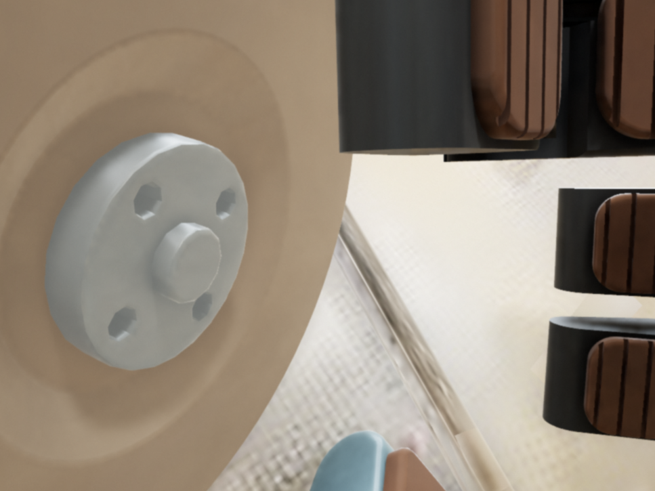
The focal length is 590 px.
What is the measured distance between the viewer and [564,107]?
0.212 feet

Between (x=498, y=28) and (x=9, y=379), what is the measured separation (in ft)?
0.192

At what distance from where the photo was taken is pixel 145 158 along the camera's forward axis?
6.5cm

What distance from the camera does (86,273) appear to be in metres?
0.062

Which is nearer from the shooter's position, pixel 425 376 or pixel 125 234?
pixel 125 234

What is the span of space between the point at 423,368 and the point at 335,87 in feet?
0.181

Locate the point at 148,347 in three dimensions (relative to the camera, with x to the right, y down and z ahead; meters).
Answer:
(-0.022, 0.013, 0.074)

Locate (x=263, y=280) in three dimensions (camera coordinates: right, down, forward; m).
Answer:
(-0.011, 0.006, 0.099)

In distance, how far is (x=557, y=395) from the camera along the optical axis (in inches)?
4.28

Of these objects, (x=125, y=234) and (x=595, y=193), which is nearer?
(x=125, y=234)

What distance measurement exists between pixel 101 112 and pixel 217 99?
0.018 m

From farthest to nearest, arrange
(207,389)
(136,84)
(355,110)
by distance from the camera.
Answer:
(207,389)
(136,84)
(355,110)

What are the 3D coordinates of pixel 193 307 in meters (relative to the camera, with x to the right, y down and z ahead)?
(-0.019, 0.009, 0.085)

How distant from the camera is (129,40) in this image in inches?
2.31

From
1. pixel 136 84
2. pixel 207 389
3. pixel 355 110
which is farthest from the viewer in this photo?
pixel 207 389

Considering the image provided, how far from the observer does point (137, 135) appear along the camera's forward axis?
2.76 inches

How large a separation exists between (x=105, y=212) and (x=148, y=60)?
1.7 centimetres

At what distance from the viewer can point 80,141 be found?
63 mm

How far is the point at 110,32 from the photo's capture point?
0.056m

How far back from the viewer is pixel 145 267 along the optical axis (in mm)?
69

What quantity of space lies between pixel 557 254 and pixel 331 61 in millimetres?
56

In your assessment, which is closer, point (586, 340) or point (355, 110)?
point (355, 110)
